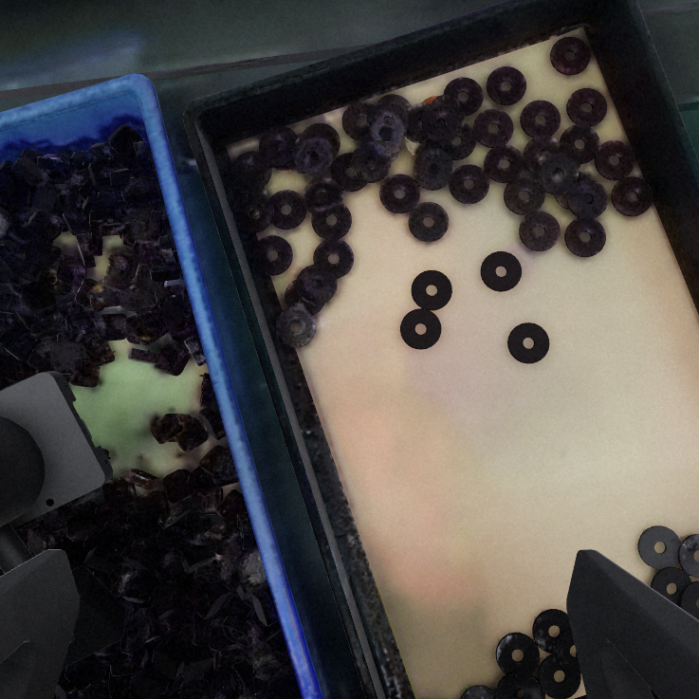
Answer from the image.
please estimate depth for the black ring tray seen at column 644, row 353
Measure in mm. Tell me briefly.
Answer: Roughly 426 mm from the viewpoint.
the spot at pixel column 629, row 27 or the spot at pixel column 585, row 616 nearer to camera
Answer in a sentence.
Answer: The closer one is the spot at pixel column 585, row 616.
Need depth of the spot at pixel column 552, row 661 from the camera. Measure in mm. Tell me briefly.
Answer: Looks like 393 mm.
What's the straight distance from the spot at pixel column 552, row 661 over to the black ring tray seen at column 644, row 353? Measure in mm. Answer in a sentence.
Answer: They're about 222 mm apart.
